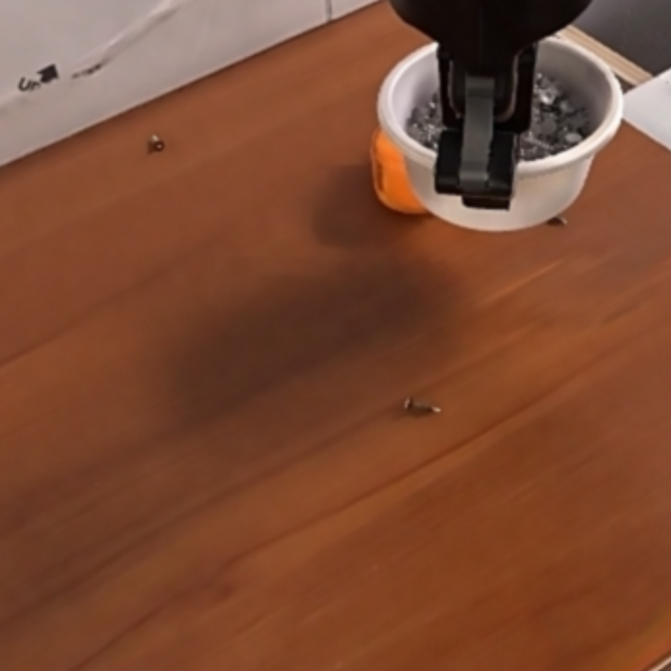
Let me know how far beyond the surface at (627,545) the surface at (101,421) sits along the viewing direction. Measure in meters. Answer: ~0.071 metres.
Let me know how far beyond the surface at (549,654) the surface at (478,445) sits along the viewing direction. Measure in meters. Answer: ~0.067 metres.
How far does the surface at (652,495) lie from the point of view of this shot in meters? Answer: ~0.427 metres.
